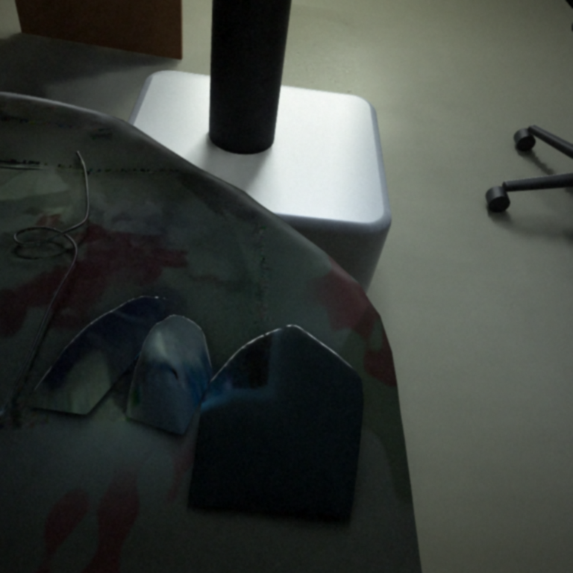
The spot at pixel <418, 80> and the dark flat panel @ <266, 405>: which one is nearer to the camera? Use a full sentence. Comparing the spot at pixel <418, 80> with the dark flat panel @ <266, 405>, the nearer to the camera is the dark flat panel @ <266, 405>.
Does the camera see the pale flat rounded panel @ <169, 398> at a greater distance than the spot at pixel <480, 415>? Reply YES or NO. NO
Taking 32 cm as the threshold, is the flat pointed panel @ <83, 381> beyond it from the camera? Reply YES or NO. YES
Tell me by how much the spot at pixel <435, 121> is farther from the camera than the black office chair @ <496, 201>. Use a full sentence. The extra depth of the spot at pixel <435, 121> over the black office chair @ <496, 201> is 31.0 cm.
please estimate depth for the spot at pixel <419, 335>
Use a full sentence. From the viewpoint of this photo, the spot at pixel <419, 335> is 116.2 cm away.
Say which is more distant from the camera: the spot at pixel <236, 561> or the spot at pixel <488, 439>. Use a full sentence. Of the spot at pixel <236, 561> and the spot at pixel <488, 439>, the one sitting further away is the spot at pixel <488, 439>.
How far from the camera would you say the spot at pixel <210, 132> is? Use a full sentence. The spot at pixel <210, 132> has a depth from the camera of 108.8 cm.
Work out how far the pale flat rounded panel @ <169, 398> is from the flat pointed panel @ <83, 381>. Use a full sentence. Going straight from the pale flat rounded panel @ <169, 398> to the flat pointed panel @ <83, 381> covers 7.5 cm.
